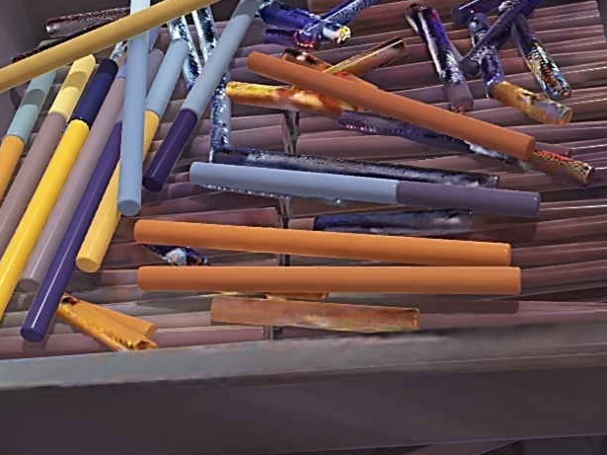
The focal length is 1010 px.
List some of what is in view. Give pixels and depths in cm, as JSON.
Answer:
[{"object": "mauve-brown pen", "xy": [39, 159], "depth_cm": 37.6}, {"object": "orange pen", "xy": [233, 236], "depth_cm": 32.8}]

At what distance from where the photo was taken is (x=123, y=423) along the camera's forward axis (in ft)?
0.95

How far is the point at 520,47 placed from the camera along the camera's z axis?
0.38 meters

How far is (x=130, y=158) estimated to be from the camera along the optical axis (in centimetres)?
35.3

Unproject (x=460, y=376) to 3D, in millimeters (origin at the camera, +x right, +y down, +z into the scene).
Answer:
(40, 38, 260)

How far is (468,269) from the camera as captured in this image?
0.984 feet

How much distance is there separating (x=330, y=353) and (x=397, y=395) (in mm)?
36

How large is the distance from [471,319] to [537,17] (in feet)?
0.49

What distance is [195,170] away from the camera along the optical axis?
1.161 ft

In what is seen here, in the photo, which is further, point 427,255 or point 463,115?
point 463,115

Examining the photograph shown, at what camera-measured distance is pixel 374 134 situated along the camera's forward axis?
0.37m

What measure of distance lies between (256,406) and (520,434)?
0.08 metres

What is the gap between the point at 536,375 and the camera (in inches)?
10.17

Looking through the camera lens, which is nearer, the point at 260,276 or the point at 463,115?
the point at 260,276

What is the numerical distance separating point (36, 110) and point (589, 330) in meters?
0.25

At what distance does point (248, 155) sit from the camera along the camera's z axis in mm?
362

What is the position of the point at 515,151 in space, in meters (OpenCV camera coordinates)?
(0.069, -0.025, 0.335)

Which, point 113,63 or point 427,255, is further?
point 113,63
